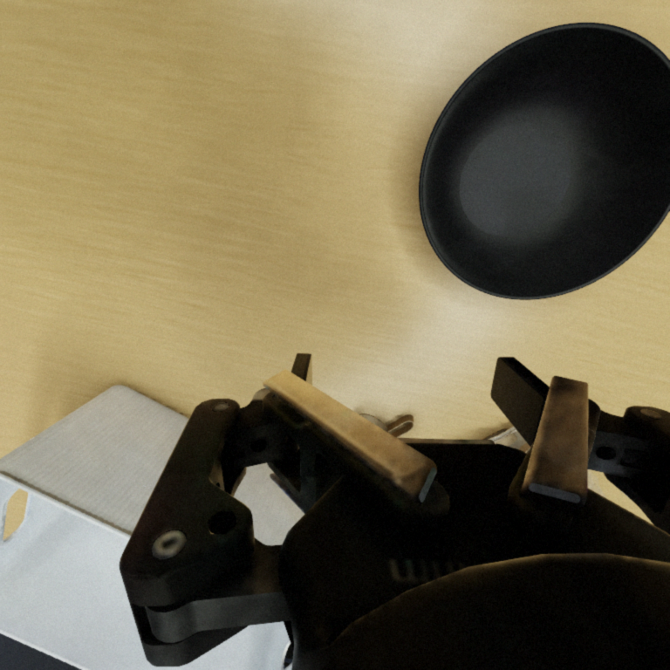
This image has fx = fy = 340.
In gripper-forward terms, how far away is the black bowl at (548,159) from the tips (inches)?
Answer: 6.4
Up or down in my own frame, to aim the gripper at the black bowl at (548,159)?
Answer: up
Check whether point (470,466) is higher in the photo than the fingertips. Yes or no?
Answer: No
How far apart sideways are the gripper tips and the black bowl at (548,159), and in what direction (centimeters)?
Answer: 14.2 right
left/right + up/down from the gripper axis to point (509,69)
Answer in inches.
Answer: 3.4 right, then 6.3 up
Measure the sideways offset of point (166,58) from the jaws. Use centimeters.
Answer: 18.0 left
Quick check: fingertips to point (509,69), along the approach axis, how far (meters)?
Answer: 0.132
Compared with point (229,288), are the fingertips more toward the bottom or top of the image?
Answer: Bottom
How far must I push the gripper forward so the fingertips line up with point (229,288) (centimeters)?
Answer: 20.7
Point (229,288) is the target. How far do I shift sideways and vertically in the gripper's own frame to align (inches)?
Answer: 5.9 left, then 0.4 down
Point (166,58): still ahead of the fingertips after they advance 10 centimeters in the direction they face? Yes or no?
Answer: Yes
